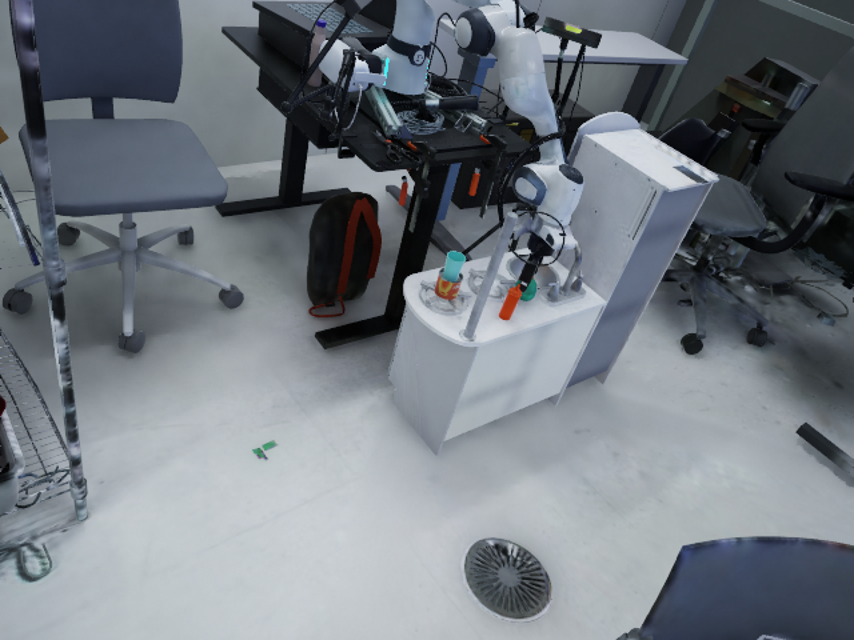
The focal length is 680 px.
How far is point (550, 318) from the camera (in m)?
1.837
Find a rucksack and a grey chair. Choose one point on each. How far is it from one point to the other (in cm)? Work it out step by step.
Rucksack: pixel (354, 235), depth ≈ 219.5 cm
Grey chair: pixel (783, 187), depth ≈ 266.6 cm
Gap in the image plane ≈ 166.1 cm
Depth gap = 266.6 - 219.5 = 47.1 cm
Distance = √(gap in the image plane² + depth gap²) = √(166.1² + 47.1²) = 172.6 cm
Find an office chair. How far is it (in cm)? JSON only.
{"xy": [134, 150], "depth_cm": 194.6}
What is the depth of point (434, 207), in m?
2.075
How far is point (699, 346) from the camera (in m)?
2.644
